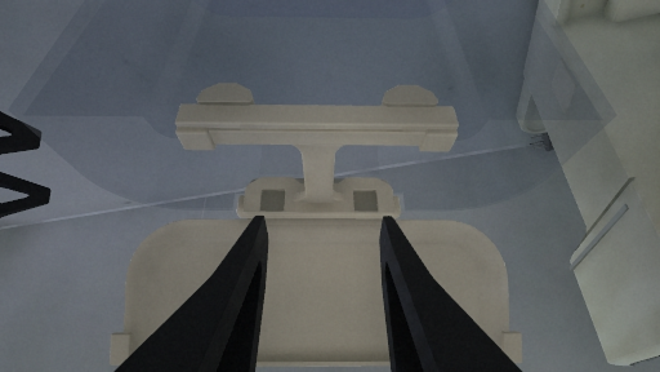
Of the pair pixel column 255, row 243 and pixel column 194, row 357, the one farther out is pixel column 255, row 243.
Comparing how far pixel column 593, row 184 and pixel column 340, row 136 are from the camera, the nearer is pixel column 340, row 136.
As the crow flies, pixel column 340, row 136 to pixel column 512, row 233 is 40.7 centimeters.
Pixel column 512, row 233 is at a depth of 44.8 centimeters.
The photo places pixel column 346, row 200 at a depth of 16.5 centimeters.
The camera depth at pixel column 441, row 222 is 17.3 centimeters.
